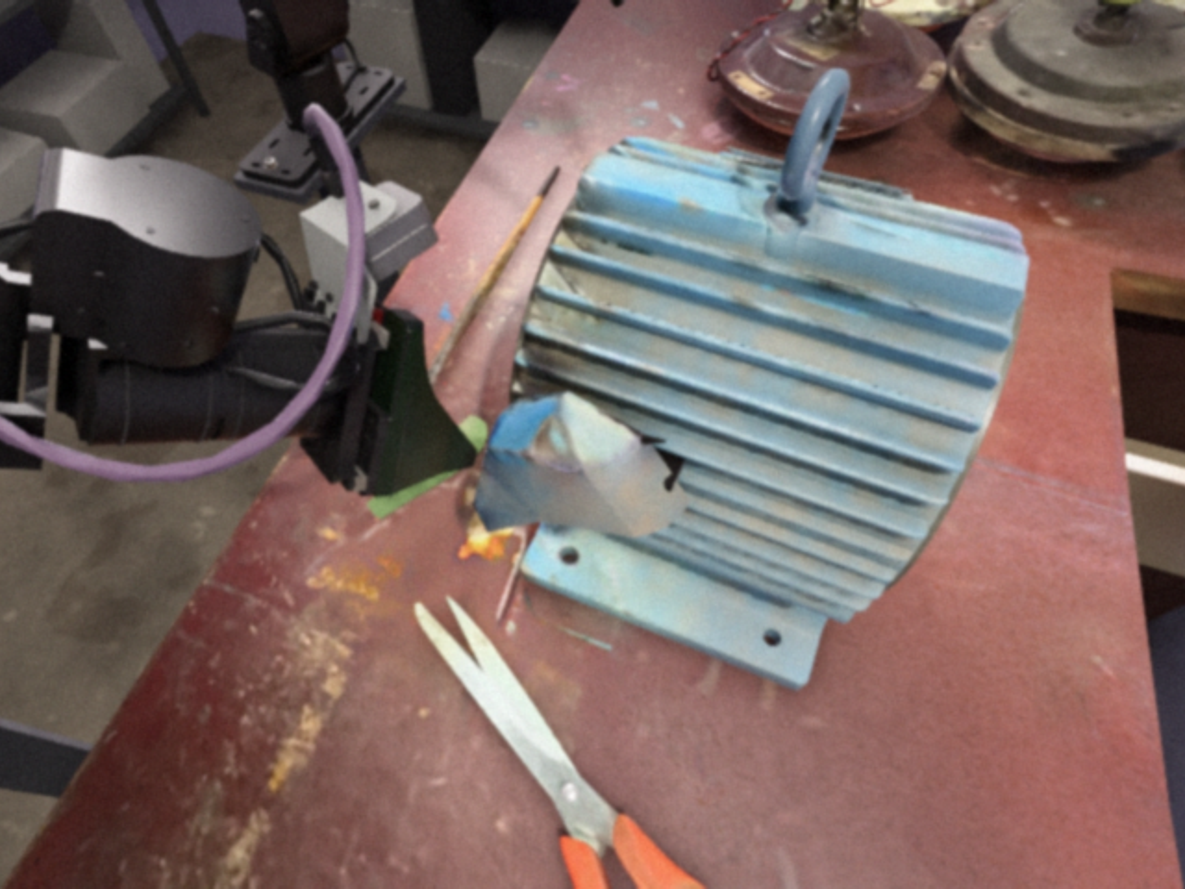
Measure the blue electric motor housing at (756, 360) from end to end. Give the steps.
True span ≈ 26.4 cm
Edges: (646, 629), (834, 174)
Apparent span = √((834 − 646)² + (629 − 174)²) = 492 px
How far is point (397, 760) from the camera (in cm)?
39.1
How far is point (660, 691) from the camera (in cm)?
40.6
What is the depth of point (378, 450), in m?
0.364
